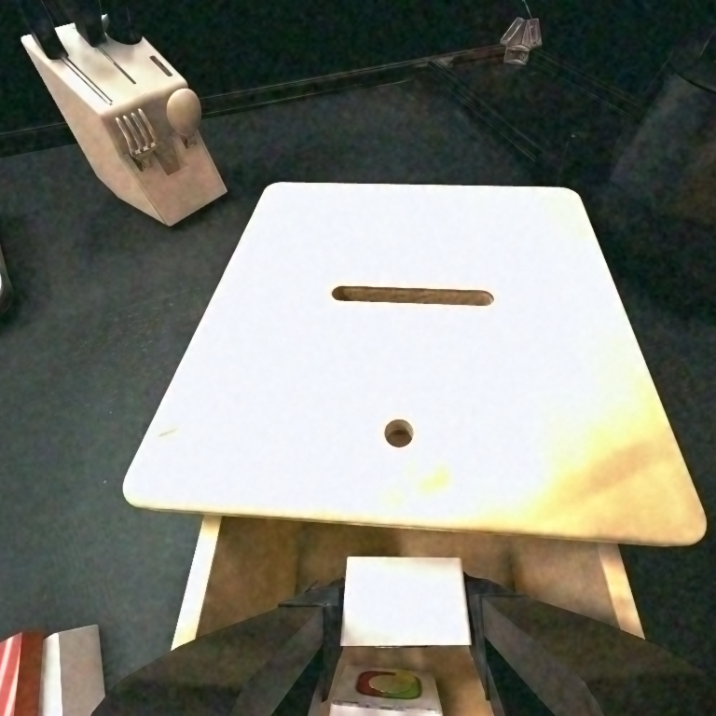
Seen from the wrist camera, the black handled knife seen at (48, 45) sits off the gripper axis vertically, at 29.1 cm up.
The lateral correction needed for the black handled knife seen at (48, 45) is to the left.
